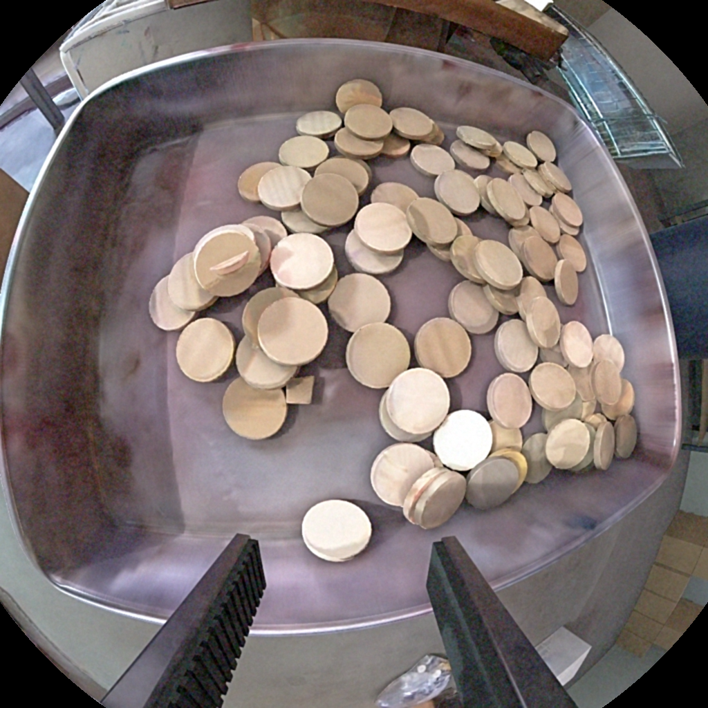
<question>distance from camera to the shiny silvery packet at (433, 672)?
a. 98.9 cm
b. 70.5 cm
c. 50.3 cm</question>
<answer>b.</answer>
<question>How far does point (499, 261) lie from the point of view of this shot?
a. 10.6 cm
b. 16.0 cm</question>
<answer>b.</answer>
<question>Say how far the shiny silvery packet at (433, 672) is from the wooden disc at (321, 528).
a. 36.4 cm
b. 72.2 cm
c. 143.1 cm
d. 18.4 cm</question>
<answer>c.</answer>
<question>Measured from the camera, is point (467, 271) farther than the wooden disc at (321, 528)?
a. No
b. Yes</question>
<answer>b.</answer>
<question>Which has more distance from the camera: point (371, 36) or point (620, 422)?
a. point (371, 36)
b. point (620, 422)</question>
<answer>a.</answer>
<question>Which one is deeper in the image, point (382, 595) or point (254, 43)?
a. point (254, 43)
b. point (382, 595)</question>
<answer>a.</answer>
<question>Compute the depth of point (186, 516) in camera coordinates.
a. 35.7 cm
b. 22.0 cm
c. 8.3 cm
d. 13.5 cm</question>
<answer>d.</answer>
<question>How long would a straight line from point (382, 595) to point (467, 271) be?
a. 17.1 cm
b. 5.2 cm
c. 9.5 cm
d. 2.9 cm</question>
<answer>a.</answer>
